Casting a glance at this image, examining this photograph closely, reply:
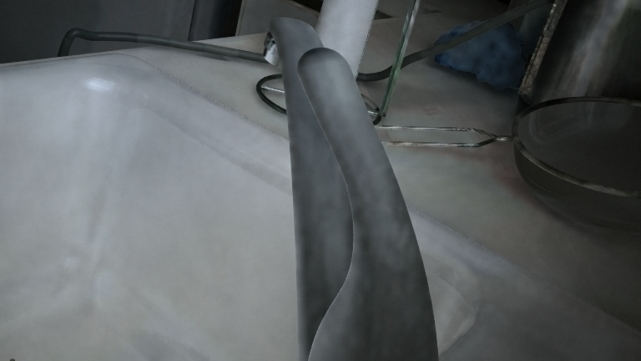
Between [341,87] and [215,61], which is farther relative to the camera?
[215,61]

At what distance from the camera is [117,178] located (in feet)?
2.419

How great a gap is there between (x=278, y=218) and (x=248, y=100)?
0.572 ft

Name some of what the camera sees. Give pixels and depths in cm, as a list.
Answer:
- round mesh utensil [593,161]: 80.3 cm
- grey cord [158,40]: 84.9 cm
- thin green rod [385,103]: 81.9 cm

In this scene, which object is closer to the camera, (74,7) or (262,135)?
(262,135)

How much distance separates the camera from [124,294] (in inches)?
29.11

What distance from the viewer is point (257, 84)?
808 millimetres

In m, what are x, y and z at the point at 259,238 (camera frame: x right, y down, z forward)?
(-0.048, 0.046, 0.655)

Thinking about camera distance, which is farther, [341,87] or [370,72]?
[370,72]

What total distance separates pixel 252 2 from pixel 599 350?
1.115m

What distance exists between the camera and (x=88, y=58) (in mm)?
729

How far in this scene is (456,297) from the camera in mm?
559

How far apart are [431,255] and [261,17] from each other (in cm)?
99.8

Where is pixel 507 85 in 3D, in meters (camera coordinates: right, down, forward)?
(0.224, -0.113, 0.998)

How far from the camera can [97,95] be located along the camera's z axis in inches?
28.05

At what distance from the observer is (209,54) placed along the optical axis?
34.20 inches

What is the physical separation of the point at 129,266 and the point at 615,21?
52.9cm

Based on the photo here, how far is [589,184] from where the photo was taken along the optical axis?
665 mm
